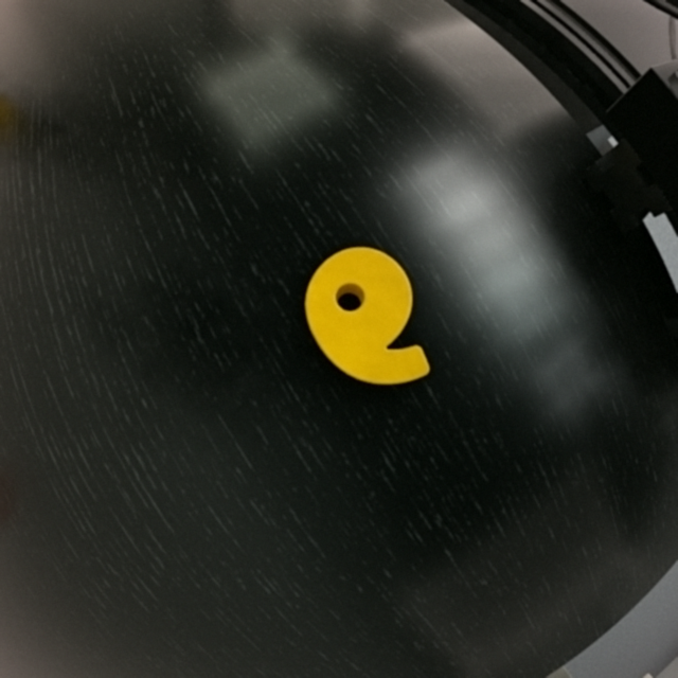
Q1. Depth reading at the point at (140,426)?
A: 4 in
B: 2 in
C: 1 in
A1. A

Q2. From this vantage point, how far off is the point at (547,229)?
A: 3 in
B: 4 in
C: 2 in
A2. B

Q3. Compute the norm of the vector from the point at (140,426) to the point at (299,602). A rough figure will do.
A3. 3 in.

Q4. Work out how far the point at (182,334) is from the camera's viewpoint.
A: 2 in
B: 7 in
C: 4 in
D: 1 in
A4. C

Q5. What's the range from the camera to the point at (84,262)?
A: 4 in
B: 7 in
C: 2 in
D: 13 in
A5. A

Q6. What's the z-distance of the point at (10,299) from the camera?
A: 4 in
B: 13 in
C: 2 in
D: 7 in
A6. A

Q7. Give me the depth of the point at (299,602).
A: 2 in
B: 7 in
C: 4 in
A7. C

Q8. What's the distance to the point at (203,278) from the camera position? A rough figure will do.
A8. 4 in.

